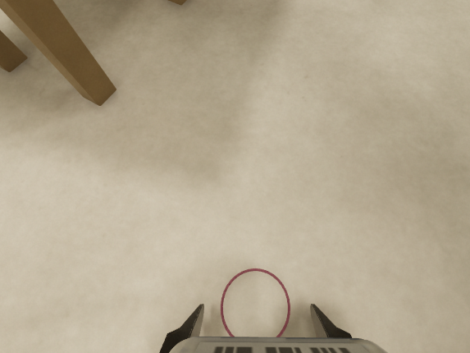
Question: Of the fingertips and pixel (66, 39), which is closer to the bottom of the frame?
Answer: the fingertips

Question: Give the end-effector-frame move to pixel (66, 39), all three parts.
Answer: 5.5 in to the left, 7.0 in up, 1.7 in forward

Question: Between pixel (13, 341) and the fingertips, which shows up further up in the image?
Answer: the fingertips

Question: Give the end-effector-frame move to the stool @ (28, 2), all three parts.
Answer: 5.6 in to the left, 7.5 in up, 0.5 in forward

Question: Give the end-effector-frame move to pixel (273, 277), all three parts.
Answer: 0.5 in to the right, 0.3 in up, 0.8 in forward

